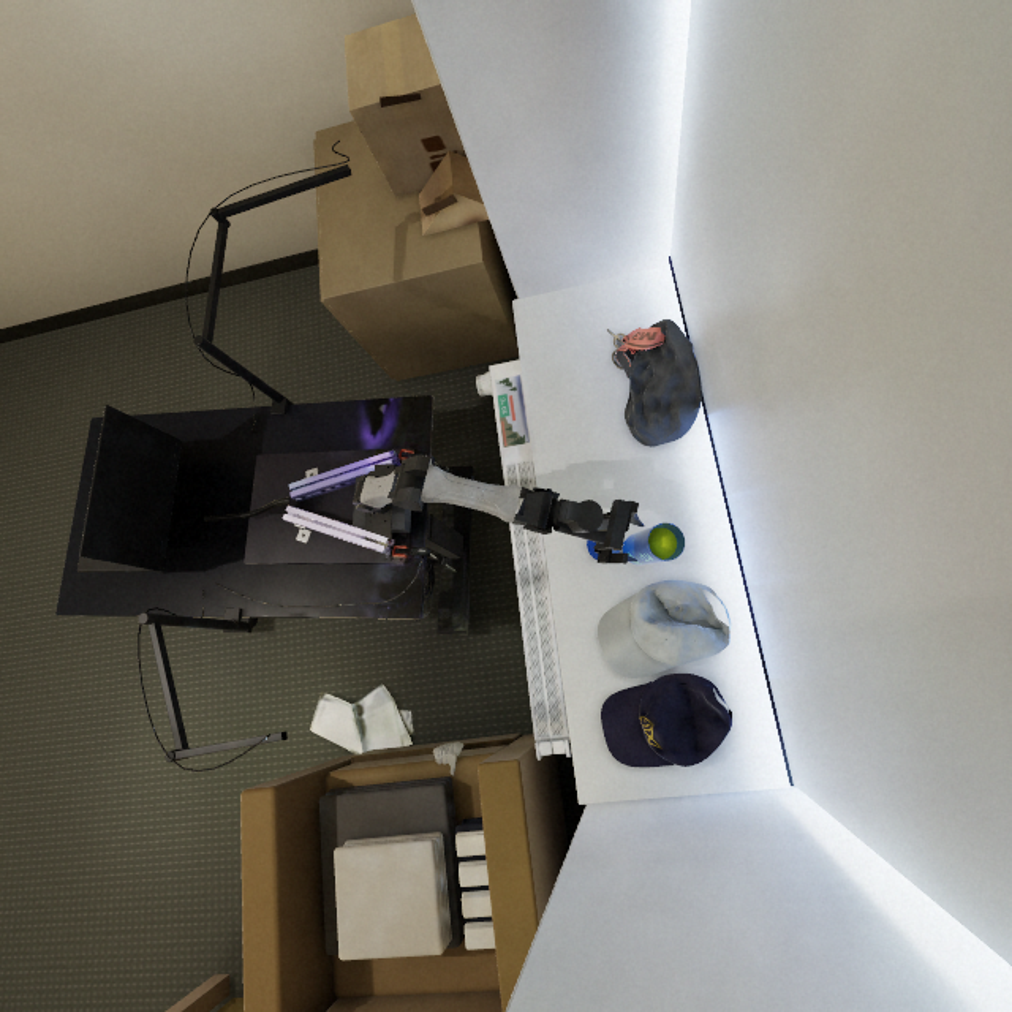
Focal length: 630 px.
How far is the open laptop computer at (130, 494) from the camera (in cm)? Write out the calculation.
Actual size ≈ 40.3 cm
Endpoints: (119, 572), (141, 420)
Size in pixels = sqrt((141 - 119)^2 + (572 - 420)^2) = 154 px
Distance = focal length * actual size / size in pixels = 630 * 40.3 / 154 = 164.9 cm
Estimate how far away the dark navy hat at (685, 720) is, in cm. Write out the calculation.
Actual size ≈ 26.8 cm
Endpoints: (600, 720), (732, 720)
Size in pixels = 732 - 600 = 132 px
Distance = focal length * actual size / size in pixels = 630 * 26.8 / 132 = 127.9 cm
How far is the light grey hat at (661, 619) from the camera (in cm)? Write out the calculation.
Actual size ≈ 17.9 cm
Endpoints: (650, 583), (675, 665)
Size in pixels = sqrt((675 - 650)^2 + (665 - 583)^2) = 86 px
Distance = focal length * actual size / size in pixels = 630 * 17.9 / 86 = 131.1 cm
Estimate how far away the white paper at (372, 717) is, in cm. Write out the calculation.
Actual size ≈ 37.2 cm
Endpoints: (310, 728), (410, 712)
Size in pixels = sqrt((410 - 310)^2 + (728 - 712)^2) = 101 px
Distance = focal length * actual size / size in pixels = 630 * 37.2 / 101 = 232.0 cm
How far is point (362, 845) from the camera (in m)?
1.59
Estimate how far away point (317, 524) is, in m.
1.62
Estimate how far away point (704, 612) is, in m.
1.37
